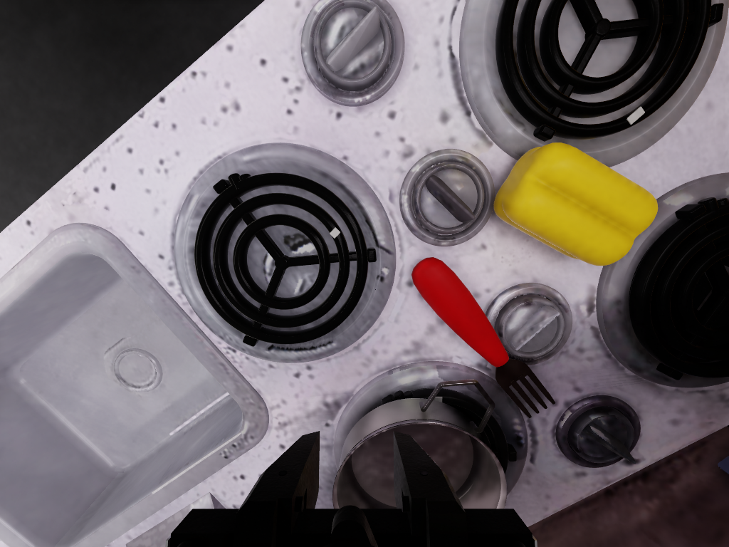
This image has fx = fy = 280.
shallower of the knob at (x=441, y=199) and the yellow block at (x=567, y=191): The yellow block.
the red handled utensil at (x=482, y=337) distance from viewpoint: 17cm.
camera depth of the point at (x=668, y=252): 16cm.
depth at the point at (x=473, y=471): 19cm.
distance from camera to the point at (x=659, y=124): 15cm.
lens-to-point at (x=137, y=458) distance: 28cm.
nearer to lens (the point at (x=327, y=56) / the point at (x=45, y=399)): The point at (x=327, y=56).
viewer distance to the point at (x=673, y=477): 19cm.
